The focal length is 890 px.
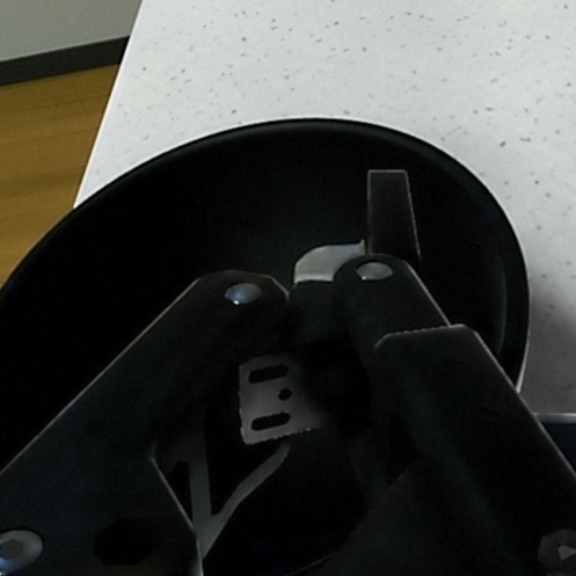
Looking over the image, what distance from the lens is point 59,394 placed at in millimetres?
218

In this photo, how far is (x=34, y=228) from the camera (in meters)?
1.730

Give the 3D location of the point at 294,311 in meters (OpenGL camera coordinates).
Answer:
(0.001, -0.003, -0.126)

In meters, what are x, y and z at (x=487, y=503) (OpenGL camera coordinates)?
(0.018, -0.019, -0.080)

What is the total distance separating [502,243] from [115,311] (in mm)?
104

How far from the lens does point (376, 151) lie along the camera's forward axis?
0.692 feet

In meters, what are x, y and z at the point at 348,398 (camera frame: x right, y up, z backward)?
(0.009, -0.015, -0.127)

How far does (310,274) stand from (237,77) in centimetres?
22.8

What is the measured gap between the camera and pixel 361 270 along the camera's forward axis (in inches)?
4.93

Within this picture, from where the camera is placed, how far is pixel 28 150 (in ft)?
6.247

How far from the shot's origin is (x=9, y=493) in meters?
0.089

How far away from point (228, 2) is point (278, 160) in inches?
7.32

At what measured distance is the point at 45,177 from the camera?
71.80 inches

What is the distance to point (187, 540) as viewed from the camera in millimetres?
83

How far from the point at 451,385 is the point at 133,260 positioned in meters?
0.150

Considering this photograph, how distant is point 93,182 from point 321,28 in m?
0.110

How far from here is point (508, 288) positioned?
0.555 ft
